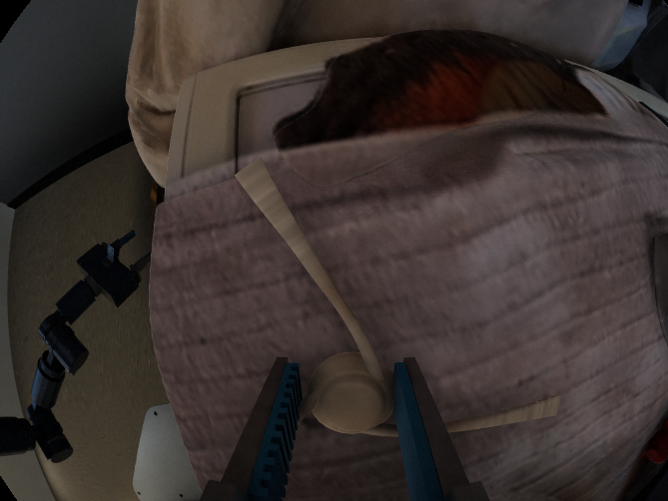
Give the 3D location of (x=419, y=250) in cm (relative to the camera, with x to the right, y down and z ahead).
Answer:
(3.5, 0.0, 11.0)

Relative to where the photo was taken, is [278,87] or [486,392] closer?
[486,392]

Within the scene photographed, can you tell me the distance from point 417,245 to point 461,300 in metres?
0.03

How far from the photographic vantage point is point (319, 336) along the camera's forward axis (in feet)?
0.37

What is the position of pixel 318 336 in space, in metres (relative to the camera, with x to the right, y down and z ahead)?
(-0.007, 0.036, 0.113)

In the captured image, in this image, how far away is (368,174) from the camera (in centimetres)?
12.1

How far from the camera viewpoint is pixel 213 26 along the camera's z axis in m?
0.14

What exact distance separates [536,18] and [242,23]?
0.782 ft

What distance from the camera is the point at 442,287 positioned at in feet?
0.35

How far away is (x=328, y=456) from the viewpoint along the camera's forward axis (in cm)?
10.2

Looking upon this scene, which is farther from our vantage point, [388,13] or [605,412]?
[388,13]

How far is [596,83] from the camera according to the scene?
102 mm

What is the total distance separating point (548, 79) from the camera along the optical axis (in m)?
0.11

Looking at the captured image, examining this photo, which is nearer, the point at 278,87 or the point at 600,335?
the point at 600,335

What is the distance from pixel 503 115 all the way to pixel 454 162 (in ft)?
0.14

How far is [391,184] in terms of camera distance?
0.12 meters

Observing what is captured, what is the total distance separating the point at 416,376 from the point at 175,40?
26.2cm

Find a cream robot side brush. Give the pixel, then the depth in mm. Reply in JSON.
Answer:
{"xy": [367, 403], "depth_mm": 75}
